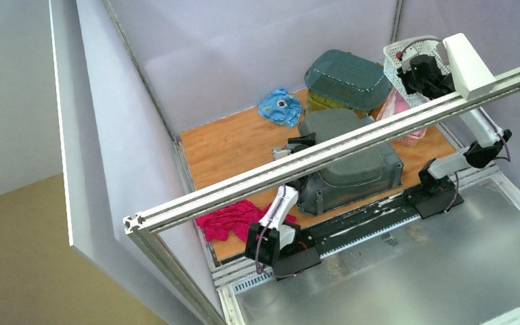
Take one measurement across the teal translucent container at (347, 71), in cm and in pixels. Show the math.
True span ≈ 35.2 cm
Edges: (311, 65), (388, 94)
Apparent span = √((388 - 311)² + (94 - 65)²) = 82 px
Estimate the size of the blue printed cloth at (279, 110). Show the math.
True span ≈ 17.7 cm
Edges: (268, 119), (297, 98)
Apparent span = √((297 - 268)² + (119 - 98)²) = 36 px
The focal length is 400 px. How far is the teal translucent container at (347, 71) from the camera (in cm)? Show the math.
Depth = focal length · true span / apparent span = 400 · 35.2 / 82 = 171.7 cm
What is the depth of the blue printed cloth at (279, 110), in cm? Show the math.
Depth = focal length · true span / apparent span = 400 · 17.7 / 36 = 196.7 cm
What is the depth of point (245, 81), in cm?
189.7
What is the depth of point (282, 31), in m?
1.754
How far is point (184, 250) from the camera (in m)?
1.175
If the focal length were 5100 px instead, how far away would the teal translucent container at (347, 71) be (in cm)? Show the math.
Depth = focal length · true span / apparent span = 5100 · 35.2 / 82 = 2189.3 cm
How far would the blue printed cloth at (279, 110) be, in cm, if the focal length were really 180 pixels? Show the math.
Depth = focal length · true span / apparent span = 180 · 17.7 / 36 = 88.5 cm
